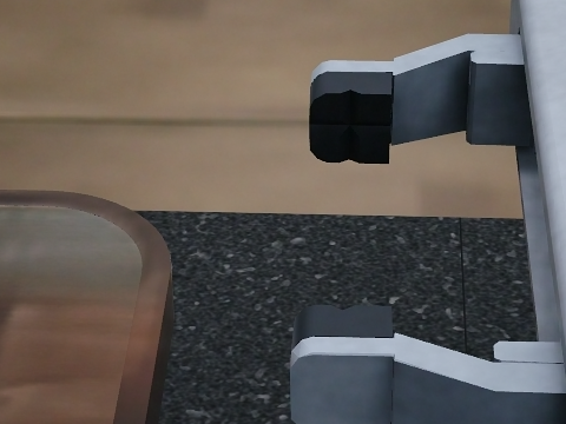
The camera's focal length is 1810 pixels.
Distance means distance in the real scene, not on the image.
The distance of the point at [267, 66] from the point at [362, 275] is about 0.47 meters.
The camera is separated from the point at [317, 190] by 1.99 meters.
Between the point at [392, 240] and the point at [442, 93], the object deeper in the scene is the point at [392, 240].
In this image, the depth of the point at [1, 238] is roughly 0.69 meters.
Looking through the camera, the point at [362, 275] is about 1.83 meters away.
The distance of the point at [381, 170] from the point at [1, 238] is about 1.35 meters.
